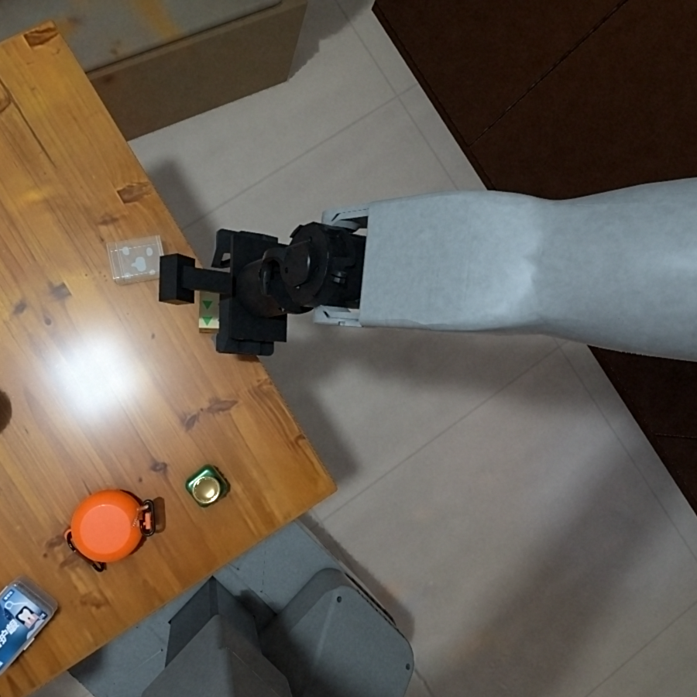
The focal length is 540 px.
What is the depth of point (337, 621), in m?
0.959
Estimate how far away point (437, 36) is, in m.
1.265
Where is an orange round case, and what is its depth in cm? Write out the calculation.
Pixel: (112, 516)
Opposite edges: (74, 552), (137, 502)
Size in pixels = √((137 − 74)² + (552 − 502)²) = 80 px
Actual size ≈ 8.7 cm
Depth = focal length × actual size ÷ size in pixels = 540 × 8.7 ÷ 80 = 58.7 cm
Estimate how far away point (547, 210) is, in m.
0.323
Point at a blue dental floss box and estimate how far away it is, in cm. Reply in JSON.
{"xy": [9, 613], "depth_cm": 59.4}
